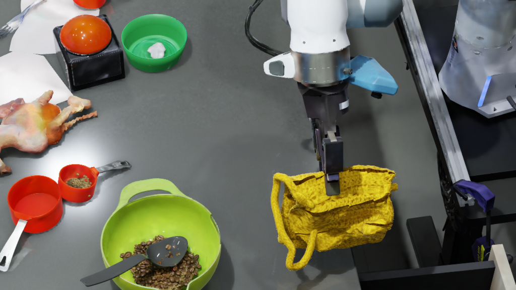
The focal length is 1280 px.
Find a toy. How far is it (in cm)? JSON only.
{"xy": [29, 130], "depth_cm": 217.4}
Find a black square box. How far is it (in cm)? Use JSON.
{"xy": [91, 63], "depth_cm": 226.3}
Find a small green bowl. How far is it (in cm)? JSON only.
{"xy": [138, 55], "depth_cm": 236.4}
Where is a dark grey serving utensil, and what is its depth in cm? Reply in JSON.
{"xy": [152, 254], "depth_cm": 202.9}
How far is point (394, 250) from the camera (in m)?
3.21
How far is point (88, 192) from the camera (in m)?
2.12
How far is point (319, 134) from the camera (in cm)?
191.4
